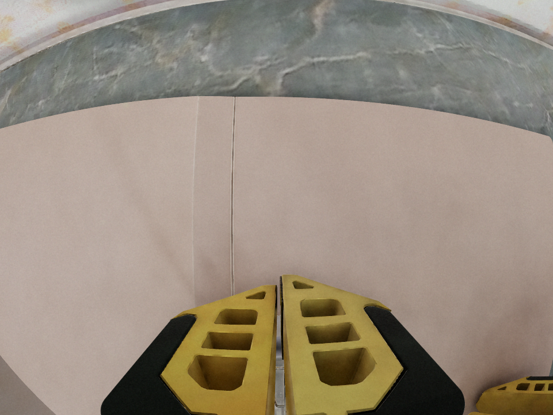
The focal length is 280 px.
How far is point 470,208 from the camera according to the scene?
0.436 ft

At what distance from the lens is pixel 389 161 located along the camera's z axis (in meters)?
0.133

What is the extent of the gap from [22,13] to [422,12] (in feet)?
1.089

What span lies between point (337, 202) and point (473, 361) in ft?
0.433

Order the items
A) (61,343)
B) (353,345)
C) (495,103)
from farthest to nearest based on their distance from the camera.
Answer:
(495,103) > (61,343) > (353,345)

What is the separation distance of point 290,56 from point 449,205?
0.403ft

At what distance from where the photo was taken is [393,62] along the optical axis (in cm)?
15.0

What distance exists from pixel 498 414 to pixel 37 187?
31.2 centimetres

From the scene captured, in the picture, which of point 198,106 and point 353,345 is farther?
point 198,106

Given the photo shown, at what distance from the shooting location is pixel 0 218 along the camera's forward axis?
12.0 cm

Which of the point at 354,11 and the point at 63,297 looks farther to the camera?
the point at 354,11

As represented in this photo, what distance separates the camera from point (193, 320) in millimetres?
62

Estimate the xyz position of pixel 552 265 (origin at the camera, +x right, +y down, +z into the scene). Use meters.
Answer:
(0.199, 0.042, 0.132)

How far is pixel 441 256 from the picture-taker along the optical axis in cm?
13.0

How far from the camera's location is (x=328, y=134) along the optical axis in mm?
132

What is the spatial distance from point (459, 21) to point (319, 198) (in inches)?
7.53

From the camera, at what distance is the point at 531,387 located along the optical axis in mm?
97

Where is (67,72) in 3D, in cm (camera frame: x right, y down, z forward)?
(-15.3, -9.8, 15.0)

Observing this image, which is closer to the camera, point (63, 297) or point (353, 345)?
point (353, 345)

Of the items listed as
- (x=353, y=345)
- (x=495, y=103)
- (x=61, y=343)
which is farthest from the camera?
(x=495, y=103)

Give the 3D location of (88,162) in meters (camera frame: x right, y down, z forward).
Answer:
(-0.098, -0.023, 0.124)

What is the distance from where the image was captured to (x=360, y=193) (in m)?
0.131
